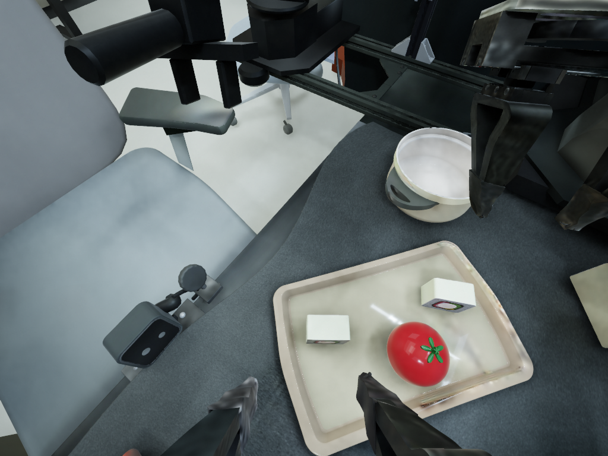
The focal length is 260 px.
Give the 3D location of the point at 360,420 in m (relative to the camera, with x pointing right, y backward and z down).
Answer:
(0.048, -0.223, 0.165)

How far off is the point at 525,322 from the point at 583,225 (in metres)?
0.13

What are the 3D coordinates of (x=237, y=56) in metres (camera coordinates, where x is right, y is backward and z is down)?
(-0.054, -0.210, -0.138)

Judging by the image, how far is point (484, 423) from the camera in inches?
8.85

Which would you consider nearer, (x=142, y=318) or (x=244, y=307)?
(x=142, y=318)

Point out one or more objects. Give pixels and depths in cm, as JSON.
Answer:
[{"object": "toy tomato", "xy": [421, 345], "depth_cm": 21.1}, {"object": "toy pot", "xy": [433, 182], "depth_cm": 35.1}, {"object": "white rectangular block", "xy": [326, 329], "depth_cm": 22.6}]

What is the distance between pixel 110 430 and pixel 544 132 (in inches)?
23.03

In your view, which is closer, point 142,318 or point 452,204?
point 142,318

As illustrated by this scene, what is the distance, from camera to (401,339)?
22.0cm

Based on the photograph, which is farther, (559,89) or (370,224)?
(559,89)

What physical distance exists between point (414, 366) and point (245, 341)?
155mm

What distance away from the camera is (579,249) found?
12.00 inches

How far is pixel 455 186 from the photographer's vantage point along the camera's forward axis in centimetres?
34.6

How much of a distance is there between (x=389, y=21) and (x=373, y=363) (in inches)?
22.97

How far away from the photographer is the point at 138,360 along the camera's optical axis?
227 millimetres

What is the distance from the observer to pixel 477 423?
225 mm

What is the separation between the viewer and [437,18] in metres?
0.44

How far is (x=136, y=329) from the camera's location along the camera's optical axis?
0.22m
